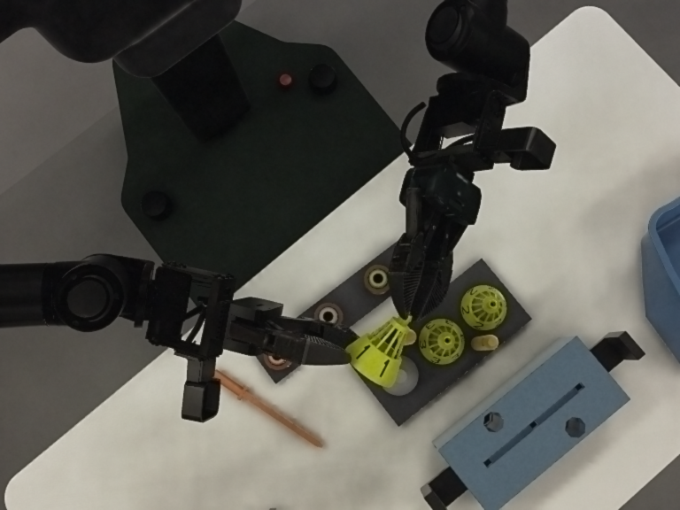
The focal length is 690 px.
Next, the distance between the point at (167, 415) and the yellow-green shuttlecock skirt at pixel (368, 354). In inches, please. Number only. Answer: 16.6
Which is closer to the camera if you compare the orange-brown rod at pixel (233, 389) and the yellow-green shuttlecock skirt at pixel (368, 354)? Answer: yellow-green shuttlecock skirt
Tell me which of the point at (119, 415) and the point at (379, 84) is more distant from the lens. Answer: point at (379, 84)
